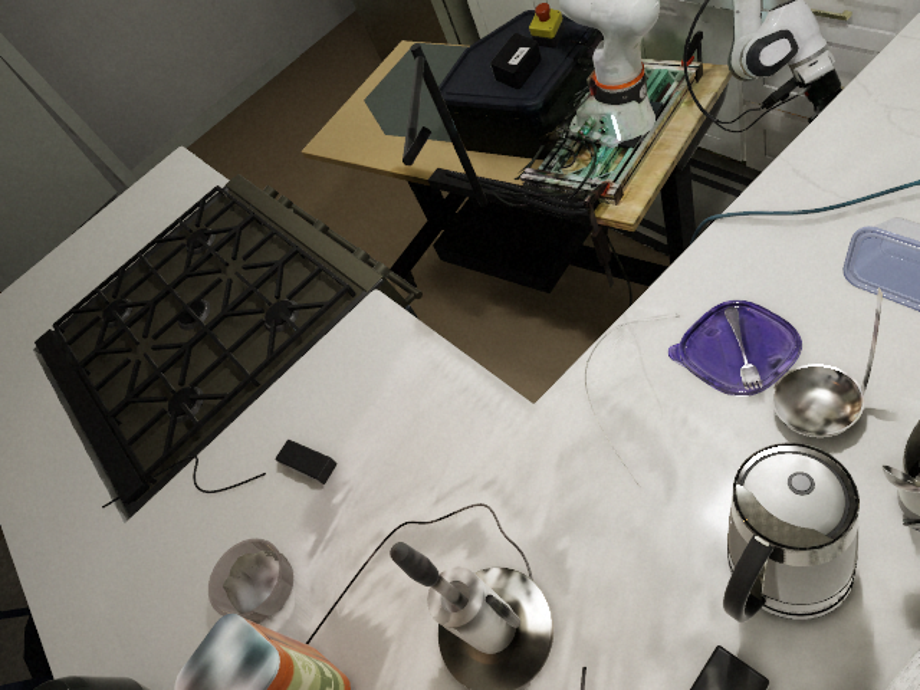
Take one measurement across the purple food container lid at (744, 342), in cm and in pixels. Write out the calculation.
Physical size ≈ 17.2 cm
Endpoints: (705, 382), (774, 313)
Size in pixels = √((774 - 705)² + (382 - 313)²) = 98 px
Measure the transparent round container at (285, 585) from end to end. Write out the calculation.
Physical size ≈ 14.1 cm
Endpoints: (222, 555), (278, 610)
Size in pixels = √((278 - 222)² + (610 - 555)²) = 78 px
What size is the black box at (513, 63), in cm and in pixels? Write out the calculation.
Physical size ≈ 13.1 cm
Endpoints: (501, 81), (531, 39)
Size in pixels = √((531 - 501)² + (81 - 39)²) = 52 px
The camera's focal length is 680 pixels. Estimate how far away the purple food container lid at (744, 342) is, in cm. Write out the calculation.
Depth = focal length · physical size / size in pixels = 680 · 17.2 / 98 = 119.3 cm
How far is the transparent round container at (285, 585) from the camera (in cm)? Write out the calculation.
Depth = focal length · physical size / size in pixels = 680 · 14.1 / 78 = 122.9 cm
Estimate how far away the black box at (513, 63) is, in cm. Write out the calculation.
Depth = focal length · physical size / size in pixels = 680 · 13.1 / 52 = 171.3 cm
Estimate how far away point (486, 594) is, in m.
0.897
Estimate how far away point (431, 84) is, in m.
1.547
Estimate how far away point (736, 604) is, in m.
0.778
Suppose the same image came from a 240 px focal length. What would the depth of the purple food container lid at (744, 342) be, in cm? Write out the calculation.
Depth = focal length · physical size / size in pixels = 240 · 17.2 / 98 = 42.1 cm
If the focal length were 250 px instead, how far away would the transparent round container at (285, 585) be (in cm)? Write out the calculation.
Depth = focal length · physical size / size in pixels = 250 · 14.1 / 78 = 45.2 cm
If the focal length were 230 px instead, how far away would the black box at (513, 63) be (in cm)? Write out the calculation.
Depth = focal length · physical size / size in pixels = 230 · 13.1 / 52 = 57.9 cm
